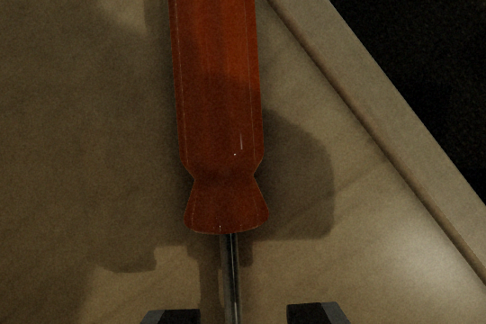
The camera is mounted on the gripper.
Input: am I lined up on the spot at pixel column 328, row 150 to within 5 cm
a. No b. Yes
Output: a.
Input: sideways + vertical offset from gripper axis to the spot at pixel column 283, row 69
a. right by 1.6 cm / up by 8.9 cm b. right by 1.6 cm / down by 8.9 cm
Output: a.
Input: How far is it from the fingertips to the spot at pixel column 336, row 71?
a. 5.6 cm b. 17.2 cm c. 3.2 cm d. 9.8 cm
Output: d.
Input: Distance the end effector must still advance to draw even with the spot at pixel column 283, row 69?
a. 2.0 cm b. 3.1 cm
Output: b.
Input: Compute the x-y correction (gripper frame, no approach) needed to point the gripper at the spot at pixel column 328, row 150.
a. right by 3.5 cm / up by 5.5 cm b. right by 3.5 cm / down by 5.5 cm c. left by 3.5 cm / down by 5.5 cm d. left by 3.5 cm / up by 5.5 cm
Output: a.
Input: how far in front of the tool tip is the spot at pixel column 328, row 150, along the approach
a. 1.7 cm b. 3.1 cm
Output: b.
